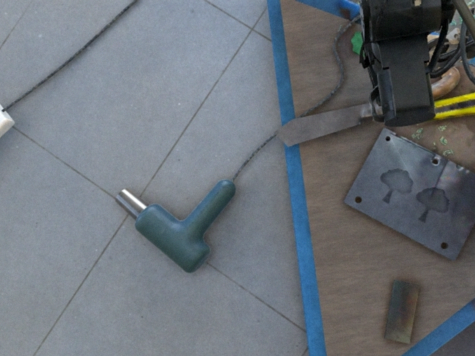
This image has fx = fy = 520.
The grey metal mould plate at <455, 201> is approximately 14.1 cm in width.
From the viewpoint of this photo, the grey metal mould plate at <455, 201> is 83.7 cm away.
The true length of the grey metal mould plate at <455, 201>, not its pixel size, is 20.0 cm.
